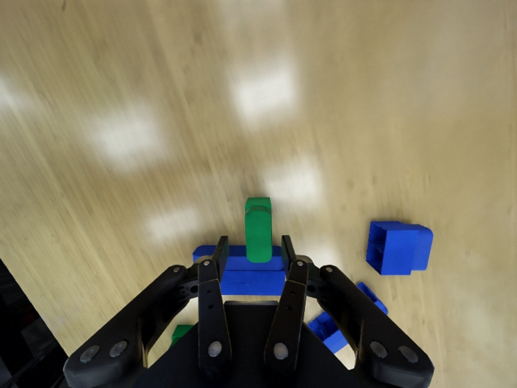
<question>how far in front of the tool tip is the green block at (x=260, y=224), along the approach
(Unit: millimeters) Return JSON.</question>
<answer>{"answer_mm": 10}</answer>
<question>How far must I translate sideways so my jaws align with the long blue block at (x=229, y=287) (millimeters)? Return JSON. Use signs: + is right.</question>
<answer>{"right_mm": -36}</answer>
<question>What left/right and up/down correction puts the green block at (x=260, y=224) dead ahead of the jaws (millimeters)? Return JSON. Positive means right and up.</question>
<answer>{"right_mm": 6, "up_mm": 16}</answer>
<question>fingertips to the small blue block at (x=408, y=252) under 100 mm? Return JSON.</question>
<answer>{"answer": false}</answer>
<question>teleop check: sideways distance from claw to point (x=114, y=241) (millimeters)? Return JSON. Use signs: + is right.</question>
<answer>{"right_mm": -214}</answer>
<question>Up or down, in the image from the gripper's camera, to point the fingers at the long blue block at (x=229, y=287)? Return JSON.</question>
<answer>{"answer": "down"}</answer>
